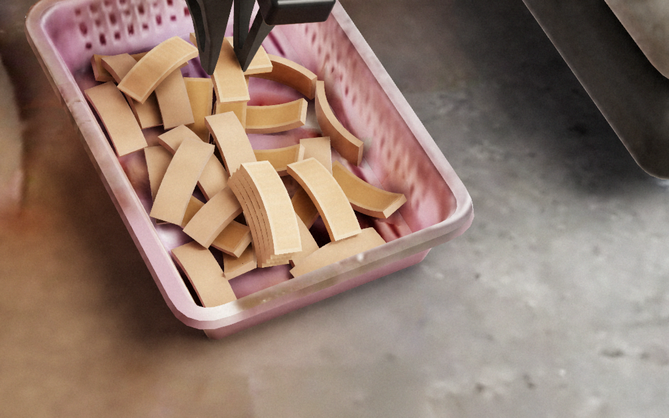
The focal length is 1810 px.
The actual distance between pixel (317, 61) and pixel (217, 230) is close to 6.6 inches.
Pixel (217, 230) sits 46.9 inches from the camera.
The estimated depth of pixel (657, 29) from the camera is 44.3 inches.
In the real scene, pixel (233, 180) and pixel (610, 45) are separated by 10.4 inches, point to point.
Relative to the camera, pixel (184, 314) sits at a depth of 43.5 inches.
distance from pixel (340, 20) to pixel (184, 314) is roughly 10.6 inches
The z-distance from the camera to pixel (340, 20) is 49.7 inches.
